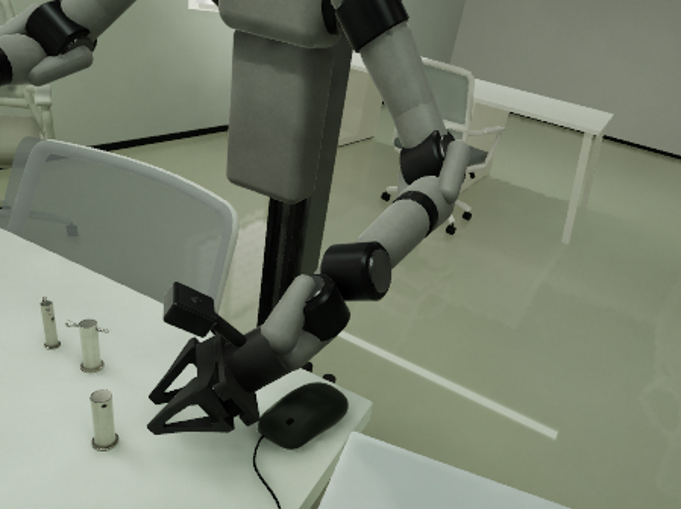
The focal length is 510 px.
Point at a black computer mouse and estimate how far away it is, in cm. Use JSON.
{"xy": [322, 409], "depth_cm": 58.5}
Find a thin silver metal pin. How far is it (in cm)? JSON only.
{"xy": [52, 344], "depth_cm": 63.5}
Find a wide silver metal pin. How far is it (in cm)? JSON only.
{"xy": [105, 421], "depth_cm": 50.9}
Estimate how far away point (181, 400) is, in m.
0.477
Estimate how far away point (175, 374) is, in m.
0.530
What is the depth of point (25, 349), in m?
0.630
